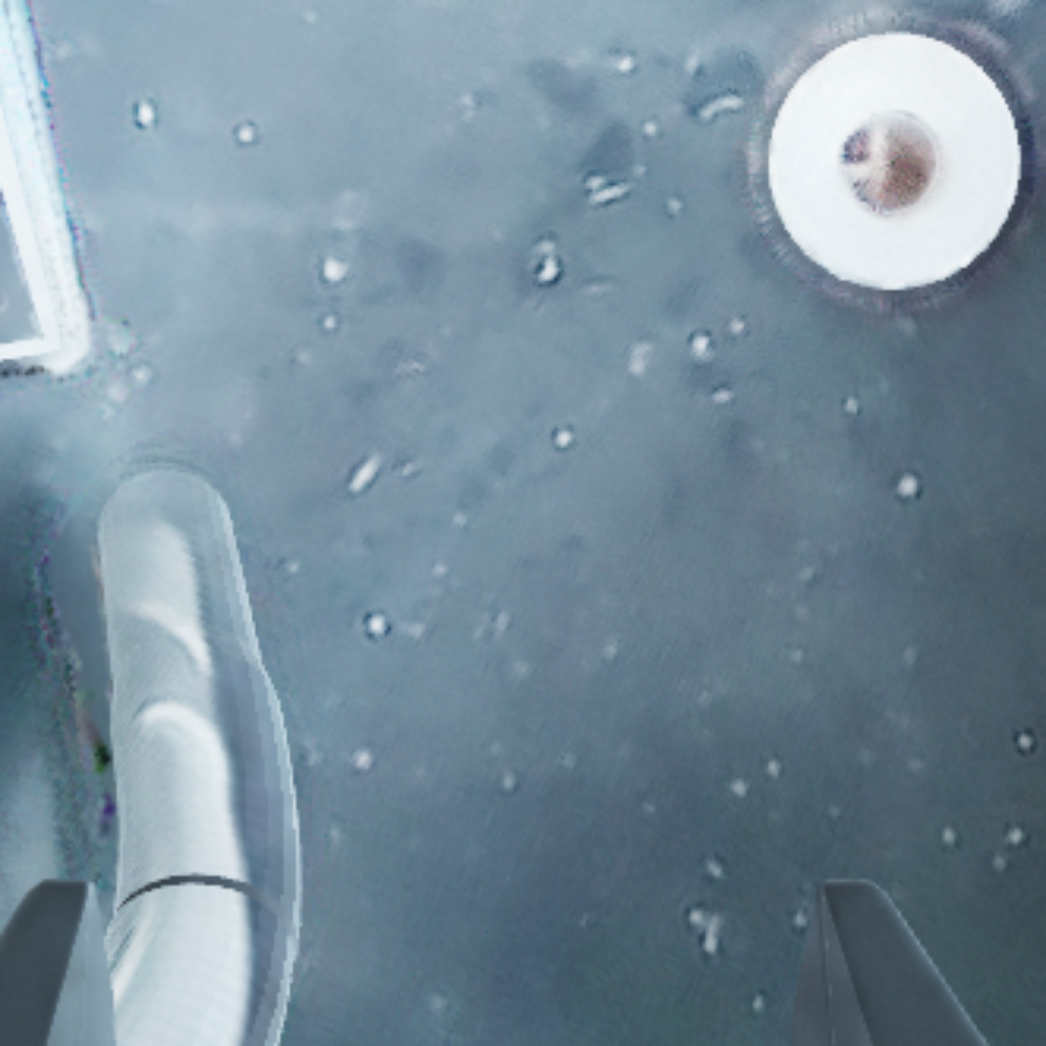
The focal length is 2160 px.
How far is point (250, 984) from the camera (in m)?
0.275
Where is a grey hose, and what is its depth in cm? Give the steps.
Pixel: (187, 792)
Edges: (120, 855), (298, 854)
Size in the image = √((298 - 120)² + (855 - 854)²) = 178 px
Actual size ≈ 2.4 cm
Depth = focal length × actual size / size in the image = 2160 × 2.4 / 178 = 29.1 cm
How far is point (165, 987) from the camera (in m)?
0.269
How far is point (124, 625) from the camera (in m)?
0.332
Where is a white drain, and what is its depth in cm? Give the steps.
Pixel: (864, 143)
Edges: (893, 35), (893, 289)
Size in the image = 289 - 35 = 254 px
Actual size ≈ 6.0 cm
Depth = focal length × actual size / size in the image = 2160 × 6.0 / 254 = 51.0 cm
